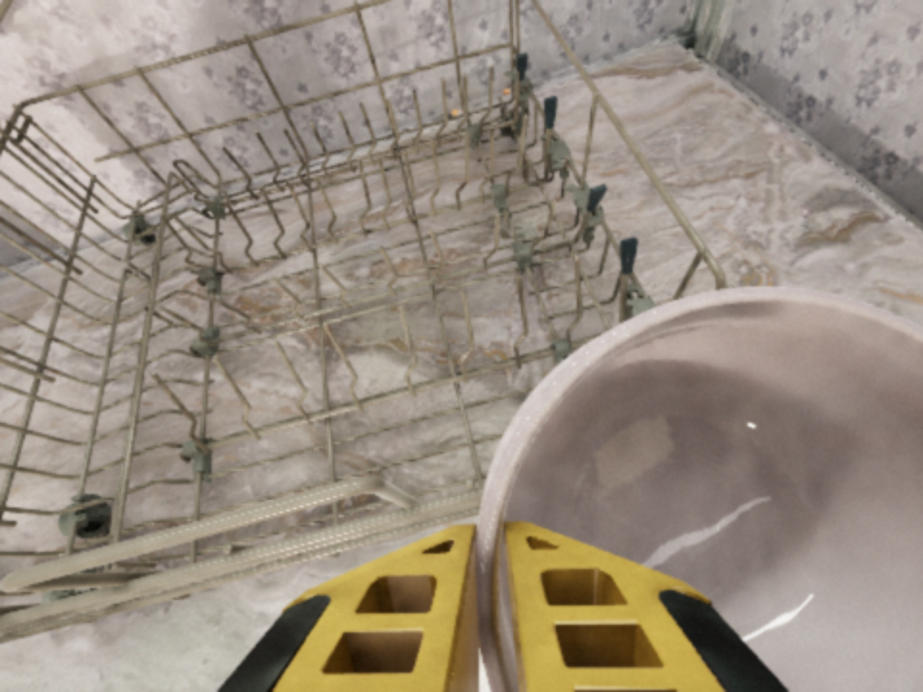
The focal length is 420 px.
Q: Relative to where the hand is now, is the metal wire dish rack seen at (79, 575) left or right?
A: right
B: left
A: B
Q: Which way, up or down in its own camera frame, should the end effector shift to point directly at the metal wire dish rack seen at (79, 575)?
A: up
B: down
A: B
Q: How far forward is the metal wire dish rack seen at (79, 575), measured from the fingertips along where the gripper points?
A: 0.8 in
B: 7.9 in
C: 1.7 in
D: 3.6 in
A: C
